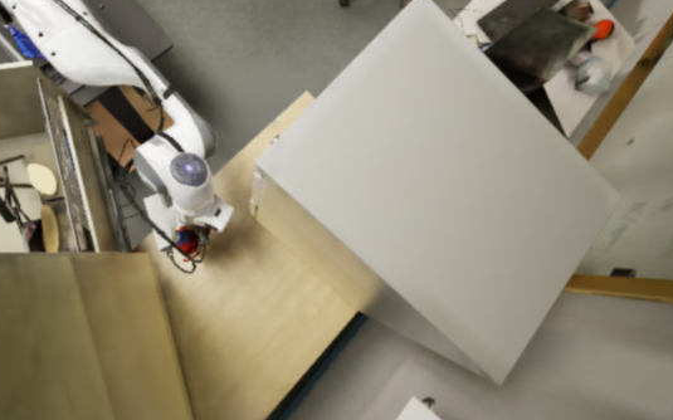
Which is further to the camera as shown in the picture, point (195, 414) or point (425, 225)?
point (195, 414)

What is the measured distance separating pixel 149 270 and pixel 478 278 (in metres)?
0.85

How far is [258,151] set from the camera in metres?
1.15

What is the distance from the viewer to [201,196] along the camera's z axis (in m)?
0.70

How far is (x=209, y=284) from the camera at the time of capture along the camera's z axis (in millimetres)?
1059

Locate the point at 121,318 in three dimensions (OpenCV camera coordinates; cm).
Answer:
(-43.1, 21.8, 68.2)

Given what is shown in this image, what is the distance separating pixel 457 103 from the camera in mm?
545

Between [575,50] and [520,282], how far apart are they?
83.3cm

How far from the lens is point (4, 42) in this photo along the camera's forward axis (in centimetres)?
106.7

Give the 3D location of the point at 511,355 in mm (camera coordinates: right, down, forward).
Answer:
(255, 213, 518)

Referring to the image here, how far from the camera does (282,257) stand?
1.12 meters

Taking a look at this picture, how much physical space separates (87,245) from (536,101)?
1338mm

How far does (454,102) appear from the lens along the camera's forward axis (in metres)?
0.54

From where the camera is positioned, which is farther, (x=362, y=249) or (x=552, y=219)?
(x=552, y=219)

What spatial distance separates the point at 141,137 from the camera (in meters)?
1.79

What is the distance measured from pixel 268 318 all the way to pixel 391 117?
0.80 meters

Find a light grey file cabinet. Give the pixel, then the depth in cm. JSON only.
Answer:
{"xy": [486, 243], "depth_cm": 52.9}

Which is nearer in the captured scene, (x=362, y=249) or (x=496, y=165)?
(x=362, y=249)
